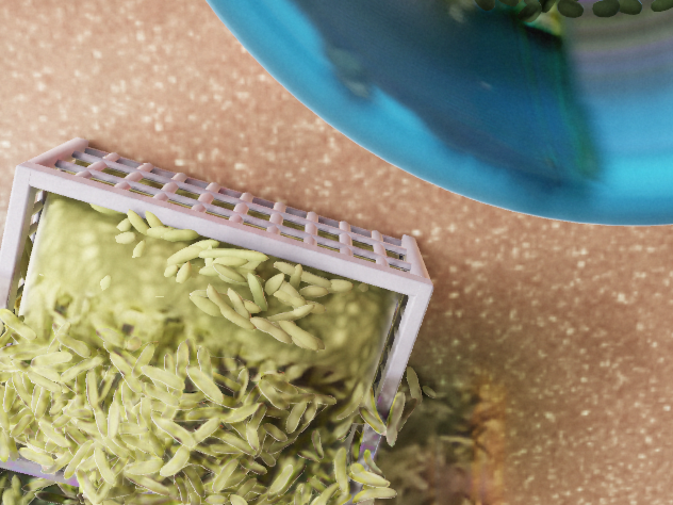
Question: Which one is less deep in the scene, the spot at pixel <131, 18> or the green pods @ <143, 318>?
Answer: Between the spot at pixel <131, 18> and the green pods @ <143, 318>, the one more in the foreground is the green pods @ <143, 318>.

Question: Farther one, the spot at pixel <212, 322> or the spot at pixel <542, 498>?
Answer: Comparing how far the spot at pixel <212, 322> and the spot at pixel <542, 498> are from the camera, the farther is the spot at pixel <542, 498>.

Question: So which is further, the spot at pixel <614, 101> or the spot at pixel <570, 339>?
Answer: Out of the spot at pixel <614, 101> and the spot at pixel <570, 339>, the one further from the camera is the spot at pixel <570, 339>.

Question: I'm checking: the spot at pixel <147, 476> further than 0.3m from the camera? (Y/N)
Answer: Y

